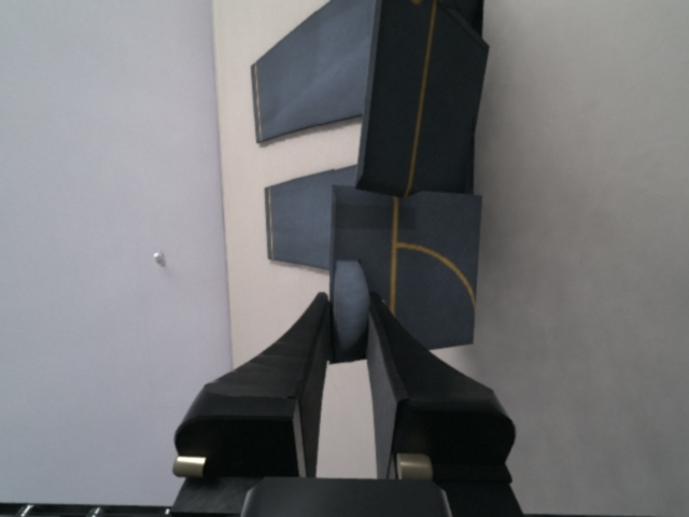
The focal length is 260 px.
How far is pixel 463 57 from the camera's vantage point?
0.418 ft

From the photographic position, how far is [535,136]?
0.630 feet

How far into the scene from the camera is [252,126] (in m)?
0.445

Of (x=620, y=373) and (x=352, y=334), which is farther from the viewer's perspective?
(x=620, y=373)

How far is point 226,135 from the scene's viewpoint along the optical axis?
510 mm

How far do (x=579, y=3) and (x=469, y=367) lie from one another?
0.904 feet

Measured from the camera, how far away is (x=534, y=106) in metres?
0.191

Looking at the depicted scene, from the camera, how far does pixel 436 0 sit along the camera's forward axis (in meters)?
0.110

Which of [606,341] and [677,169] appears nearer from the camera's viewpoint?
[677,169]

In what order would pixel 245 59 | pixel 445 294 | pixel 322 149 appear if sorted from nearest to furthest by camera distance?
1. pixel 445 294
2. pixel 322 149
3. pixel 245 59

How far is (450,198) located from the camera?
5.18 inches

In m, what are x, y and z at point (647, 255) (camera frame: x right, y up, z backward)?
(0.185, 0.002, -0.162)

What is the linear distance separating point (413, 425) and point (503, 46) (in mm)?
265

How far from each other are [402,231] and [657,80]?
0.179 metres

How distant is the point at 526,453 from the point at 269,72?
53.4cm

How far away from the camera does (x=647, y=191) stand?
159 millimetres

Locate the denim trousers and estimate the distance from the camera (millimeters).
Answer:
(427,248), 129 millimeters

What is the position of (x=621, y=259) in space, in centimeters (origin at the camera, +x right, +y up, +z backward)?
(17.7, 0.0, -16.9)
